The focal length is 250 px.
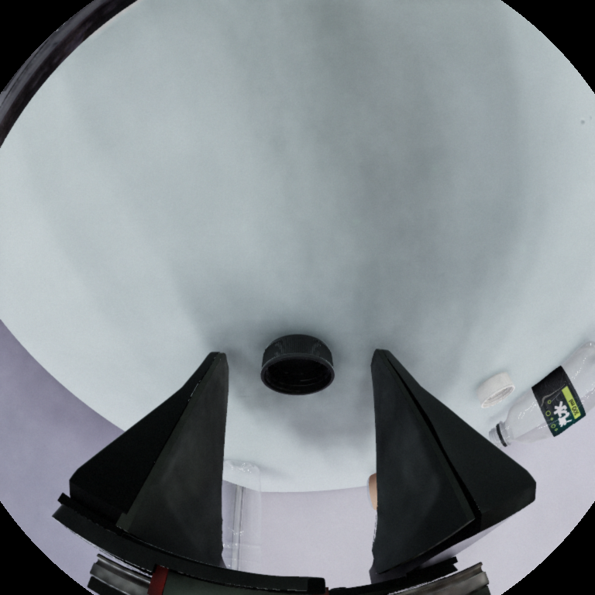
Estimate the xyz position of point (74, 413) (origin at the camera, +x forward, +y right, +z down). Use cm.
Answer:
(20.1, -28.4, 14.8)

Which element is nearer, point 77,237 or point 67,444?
point 77,237

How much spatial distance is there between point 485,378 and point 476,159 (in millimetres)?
152

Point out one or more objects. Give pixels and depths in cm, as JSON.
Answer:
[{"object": "white bottle cap", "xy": [493, 383], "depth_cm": 12.8}, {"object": "black bottle cap", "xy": [308, 361], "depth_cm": 10.8}, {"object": "clear bottle", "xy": [524, 421], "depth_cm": 14.7}]

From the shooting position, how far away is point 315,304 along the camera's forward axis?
8.9 cm

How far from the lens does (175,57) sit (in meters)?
0.04

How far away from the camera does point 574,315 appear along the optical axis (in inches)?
3.89

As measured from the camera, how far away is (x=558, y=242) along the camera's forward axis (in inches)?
2.63

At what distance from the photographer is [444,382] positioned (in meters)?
0.13

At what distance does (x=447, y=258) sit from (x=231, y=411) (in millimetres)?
151

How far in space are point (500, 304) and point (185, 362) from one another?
158mm

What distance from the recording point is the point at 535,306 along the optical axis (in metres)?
0.09

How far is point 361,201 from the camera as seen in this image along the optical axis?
6.5 centimetres

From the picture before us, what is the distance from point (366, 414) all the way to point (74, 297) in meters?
0.19

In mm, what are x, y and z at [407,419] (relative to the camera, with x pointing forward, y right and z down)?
(63, 33, 36)

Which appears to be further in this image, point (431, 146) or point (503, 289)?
point (503, 289)

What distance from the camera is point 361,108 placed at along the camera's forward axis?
4.8 cm

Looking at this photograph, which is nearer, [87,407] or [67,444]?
[67,444]
